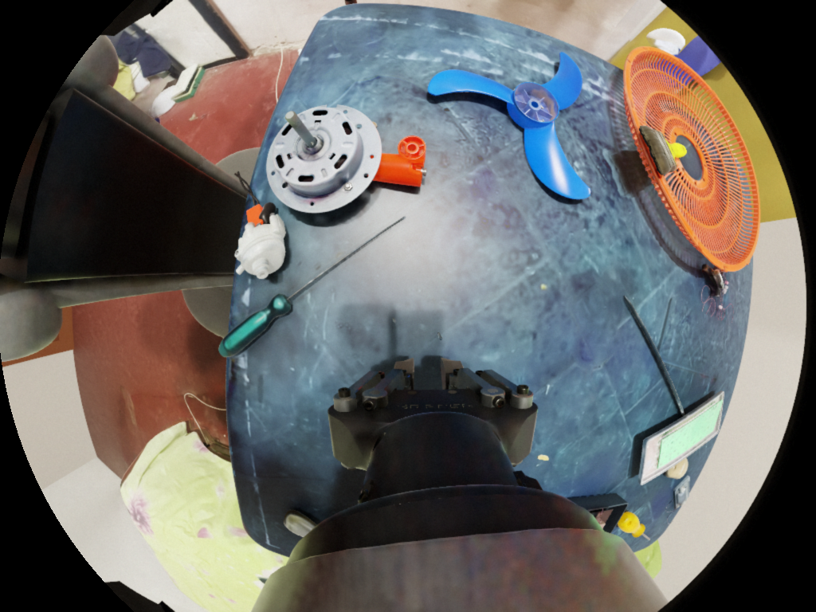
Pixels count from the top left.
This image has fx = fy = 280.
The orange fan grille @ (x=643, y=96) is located 43 centimeters from the end effector's fingertips.
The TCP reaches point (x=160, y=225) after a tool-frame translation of 32 centimeters to the left, 14 centimeters up and 1 centimeter forward.
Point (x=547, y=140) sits 24 centimeters from the gripper's fingertips.
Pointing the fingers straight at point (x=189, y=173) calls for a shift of 31 centimeters to the left and 22 centimeters up.
